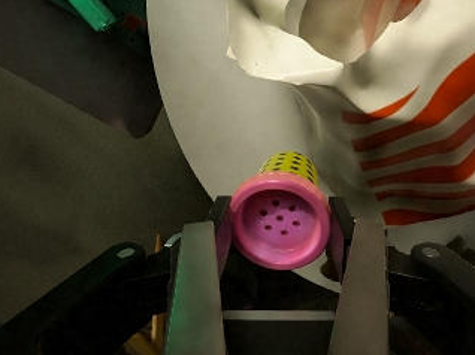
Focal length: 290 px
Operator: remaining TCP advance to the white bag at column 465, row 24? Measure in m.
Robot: Something like 0.123 m.
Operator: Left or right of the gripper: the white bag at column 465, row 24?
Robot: Right, no doubt.
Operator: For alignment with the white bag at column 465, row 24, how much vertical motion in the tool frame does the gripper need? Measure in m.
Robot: Just 0.108 m up.
